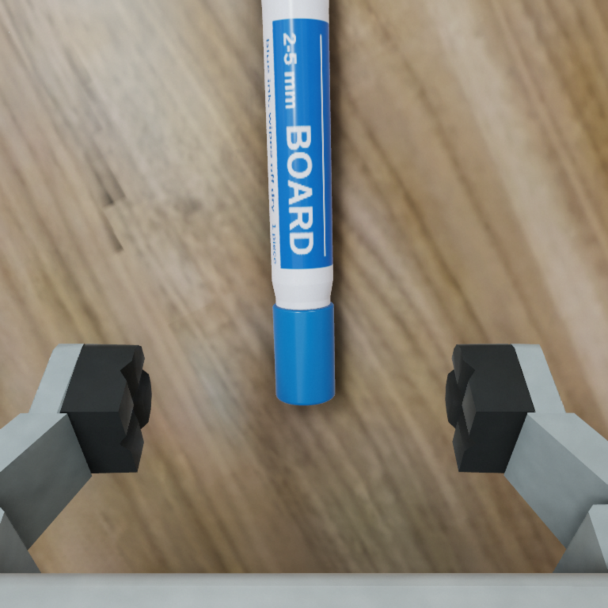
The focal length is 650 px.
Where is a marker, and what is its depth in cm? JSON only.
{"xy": [298, 254], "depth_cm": 17.3}
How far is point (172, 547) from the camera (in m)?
0.211
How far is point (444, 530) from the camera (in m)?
0.210
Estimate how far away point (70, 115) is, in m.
0.183
